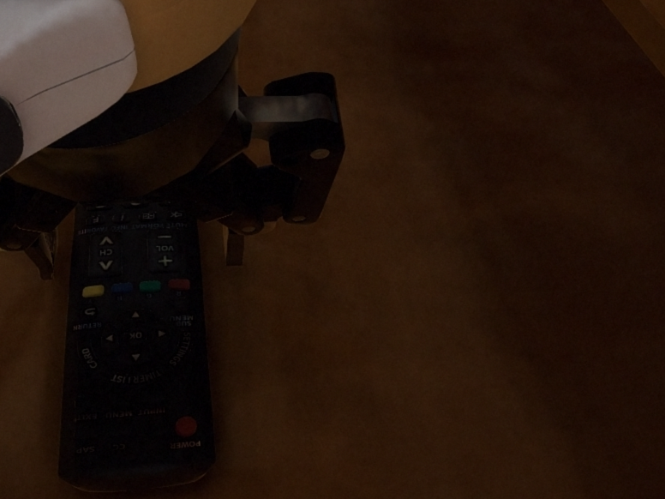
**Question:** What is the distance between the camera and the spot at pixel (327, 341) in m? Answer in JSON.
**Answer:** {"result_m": 0.315}

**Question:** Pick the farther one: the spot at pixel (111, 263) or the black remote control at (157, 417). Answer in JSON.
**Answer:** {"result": "spot at pixel (111, 263)"}

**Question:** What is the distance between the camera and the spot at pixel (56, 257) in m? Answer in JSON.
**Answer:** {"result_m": 0.336}

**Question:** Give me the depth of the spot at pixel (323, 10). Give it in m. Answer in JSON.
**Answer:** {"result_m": 0.502}

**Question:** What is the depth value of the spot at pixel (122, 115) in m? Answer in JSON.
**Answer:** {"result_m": 0.169}

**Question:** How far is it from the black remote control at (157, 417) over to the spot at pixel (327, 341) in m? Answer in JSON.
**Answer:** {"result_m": 0.083}

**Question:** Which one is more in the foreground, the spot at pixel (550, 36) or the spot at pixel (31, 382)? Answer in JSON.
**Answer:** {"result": "spot at pixel (31, 382)"}

